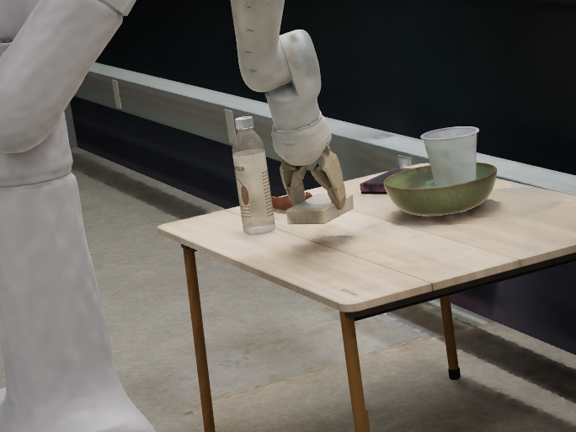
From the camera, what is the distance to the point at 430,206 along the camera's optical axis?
286.4 centimetres

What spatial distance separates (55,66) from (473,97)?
57.67 inches

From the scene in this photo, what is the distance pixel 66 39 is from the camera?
2.388m

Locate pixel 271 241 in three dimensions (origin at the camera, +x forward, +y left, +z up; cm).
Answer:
(291.0, 2.9, -4.4)

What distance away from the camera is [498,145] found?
3599mm

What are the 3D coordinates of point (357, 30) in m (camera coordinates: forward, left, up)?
(4.146, -0.173, 0.461)

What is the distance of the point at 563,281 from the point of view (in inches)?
136.26

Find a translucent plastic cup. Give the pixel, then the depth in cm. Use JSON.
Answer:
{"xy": [443, 144], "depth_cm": 287.6}

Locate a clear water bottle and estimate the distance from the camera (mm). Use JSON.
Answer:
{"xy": [247, 150], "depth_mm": 2937}

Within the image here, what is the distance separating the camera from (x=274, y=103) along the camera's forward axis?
2.711 meters

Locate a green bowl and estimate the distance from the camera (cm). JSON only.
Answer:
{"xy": [450, 200], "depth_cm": 285.3}

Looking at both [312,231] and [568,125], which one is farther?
[568,125]

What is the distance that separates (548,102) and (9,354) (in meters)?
1.289

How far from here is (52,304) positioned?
8.528 feet

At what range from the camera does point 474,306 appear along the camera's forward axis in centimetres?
386.9

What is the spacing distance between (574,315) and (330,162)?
0.910 m

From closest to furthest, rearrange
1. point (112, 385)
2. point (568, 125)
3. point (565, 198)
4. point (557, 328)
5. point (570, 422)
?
point (112, 385) → point (565, 198) → point (570, 422) → point (568, 125) → point (557, 328)

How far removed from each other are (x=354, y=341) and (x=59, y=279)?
1.547ft

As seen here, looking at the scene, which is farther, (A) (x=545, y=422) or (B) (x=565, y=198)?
(A) (x=545, y=422)

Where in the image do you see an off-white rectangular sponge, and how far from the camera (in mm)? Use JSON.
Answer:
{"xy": [301, 214], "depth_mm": 2787}

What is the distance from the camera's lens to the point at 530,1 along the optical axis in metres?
3.345
